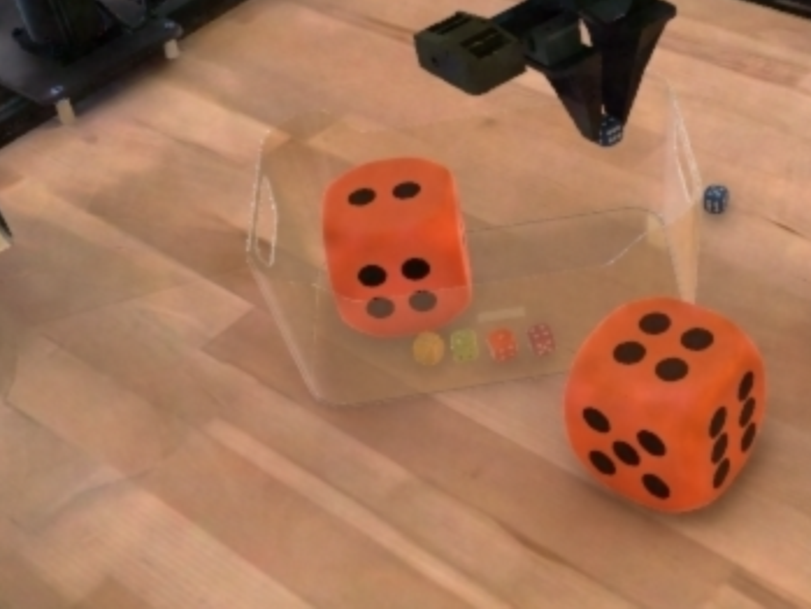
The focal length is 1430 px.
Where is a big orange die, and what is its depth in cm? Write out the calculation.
Pixel: (644, 382)
Opposite edges: (618, 492), (710, 309)
Apparent span = sqrt((710 - 618)^2 + (492 - 309)^2) = 205 px
True span: about 10.7 cm
Distance = focal length * true span / apparent span = 1430 * 10.7 / 205 = 74.6 cm
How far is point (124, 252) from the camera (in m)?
0.97
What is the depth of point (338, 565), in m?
0.74
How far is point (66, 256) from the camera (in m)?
0.97
